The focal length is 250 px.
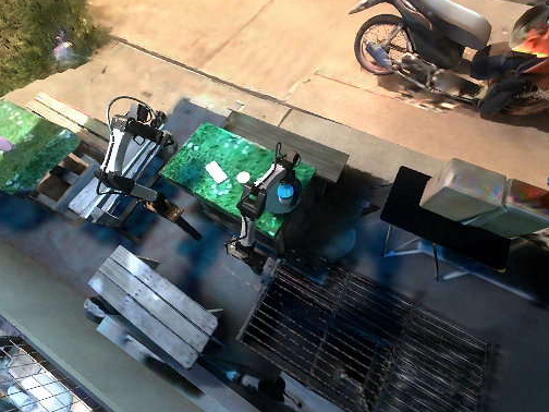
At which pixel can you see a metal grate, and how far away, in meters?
(410, 314), 1.673 meters

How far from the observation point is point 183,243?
1963 millimetres

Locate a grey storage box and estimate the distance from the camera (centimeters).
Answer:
[497,200], 122.7 centimeters

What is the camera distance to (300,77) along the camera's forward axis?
263.6cm

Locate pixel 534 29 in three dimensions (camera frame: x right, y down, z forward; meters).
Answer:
(1.740, -1.179, 1.647)

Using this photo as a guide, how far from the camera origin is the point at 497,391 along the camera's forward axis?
1.489 metres

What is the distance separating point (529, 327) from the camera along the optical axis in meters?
1.627

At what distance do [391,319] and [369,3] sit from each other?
2.487 meters

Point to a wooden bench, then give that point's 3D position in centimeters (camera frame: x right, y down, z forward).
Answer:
(124,292), at (-86.8, 50.1, 144.3)

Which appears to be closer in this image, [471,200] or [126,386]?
[126,386]

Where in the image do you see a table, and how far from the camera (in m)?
[32,135], 1.665 m

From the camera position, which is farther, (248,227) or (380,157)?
(380,157)

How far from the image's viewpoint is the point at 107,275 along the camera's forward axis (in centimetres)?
148.9

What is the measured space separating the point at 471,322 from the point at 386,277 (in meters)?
0.583

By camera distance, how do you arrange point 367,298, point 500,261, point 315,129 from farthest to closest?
point 315,129, point 367,298, point 500,261

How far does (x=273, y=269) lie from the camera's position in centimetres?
182.0

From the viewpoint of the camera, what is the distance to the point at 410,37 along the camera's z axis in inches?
84.36

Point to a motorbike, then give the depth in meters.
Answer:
(421, 11), 1.880 meters

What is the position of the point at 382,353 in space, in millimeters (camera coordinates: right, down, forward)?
(754, 1026, 1727)

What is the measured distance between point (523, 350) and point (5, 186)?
338.0 cm

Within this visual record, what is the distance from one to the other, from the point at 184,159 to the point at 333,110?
158.1cm

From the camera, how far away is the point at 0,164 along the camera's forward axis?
1581 mm
